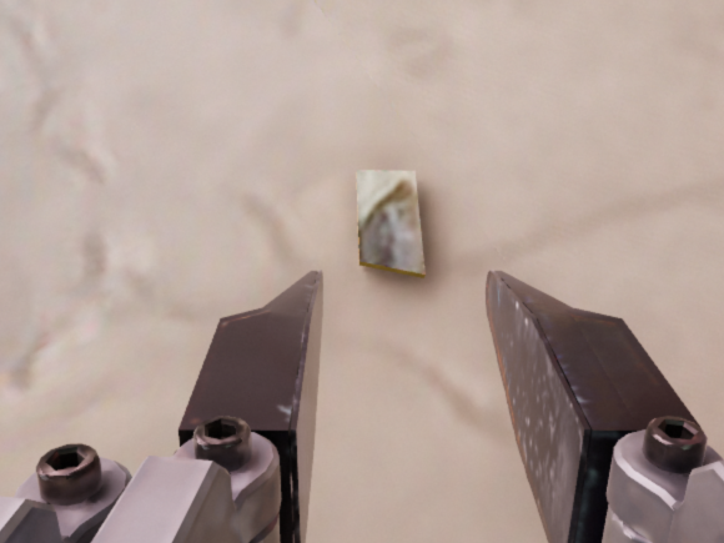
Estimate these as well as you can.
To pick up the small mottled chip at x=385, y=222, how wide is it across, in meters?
The width of the small mottled chip at x=385, y=222 is 0.014 m.
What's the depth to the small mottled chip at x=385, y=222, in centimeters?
The distance from the camera to the small mottled chip at x=385, y=222 is 16.7 cm.
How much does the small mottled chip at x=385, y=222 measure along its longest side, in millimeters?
The estimate for the length of the small mottled chip at x=385, y=222 is 23 mm.
